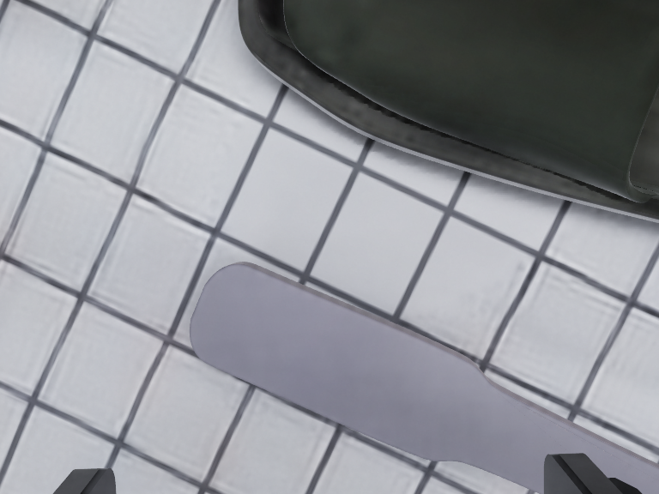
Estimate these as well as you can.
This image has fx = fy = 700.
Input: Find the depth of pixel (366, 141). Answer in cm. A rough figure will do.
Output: 27 centimetres.
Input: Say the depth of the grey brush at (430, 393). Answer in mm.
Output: 230 millimetres.
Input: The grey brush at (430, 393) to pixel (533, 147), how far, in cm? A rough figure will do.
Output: 9 centimetres.
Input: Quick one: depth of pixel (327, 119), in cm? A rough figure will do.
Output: 27 centimetres.
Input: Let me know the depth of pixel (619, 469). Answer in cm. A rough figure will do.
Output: 22 centimetres.
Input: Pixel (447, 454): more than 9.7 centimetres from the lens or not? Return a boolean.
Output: True
